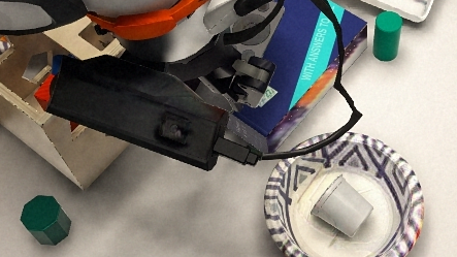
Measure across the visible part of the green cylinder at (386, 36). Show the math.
True size: about 2.9 cm
Endpoints: (373, 35), (400, 37)
Size in pixels = sqrt((400 - 373)^2 + (37 - 35)^2) = 27 px
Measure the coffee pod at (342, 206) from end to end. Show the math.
True size: about 4.7 cm
Endpoints: (323, 192), (363, 223)
Size in pixels = sqrt((363 - 323)^2 + (223 - 192)^2) = 51 px
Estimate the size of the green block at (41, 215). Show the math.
True size: about 5.2 cm
Endpoints: (30, 200), (61, 240)
Size in pixels = sqrt((61 - 30)^2 + (240 - 200)^2) = 51 px
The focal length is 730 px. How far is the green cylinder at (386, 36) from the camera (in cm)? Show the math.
Depth = focal length * true size / size in pixels = 730 * 2.9 / 27 = 78.4 cm
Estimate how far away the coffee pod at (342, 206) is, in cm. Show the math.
Depth = focal length * true size / size in pixels = 730 * 4.7 / 51 = 67.3 cm
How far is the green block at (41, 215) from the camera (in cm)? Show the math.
Depth = focal length * true size / size in pixels = 730 * 5.2 / 51 = 74.4 cm
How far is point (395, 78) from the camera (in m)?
0.822
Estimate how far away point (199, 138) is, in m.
0.495
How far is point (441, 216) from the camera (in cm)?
73.0
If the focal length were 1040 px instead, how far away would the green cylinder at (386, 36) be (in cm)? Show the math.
Depth = focal length * true size / size in pixels = 1040 * 2.9 / 27 = 111.7 cm
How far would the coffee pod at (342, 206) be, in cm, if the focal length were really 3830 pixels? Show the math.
Depth = focal length * true size / size in pixels = 3830 * 4.7 / 51 = 353.0 cm
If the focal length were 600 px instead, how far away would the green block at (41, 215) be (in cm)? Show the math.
Depth = focal length * true size / size in pixels = 600 * 5.2 / 51 = 61.2 cm
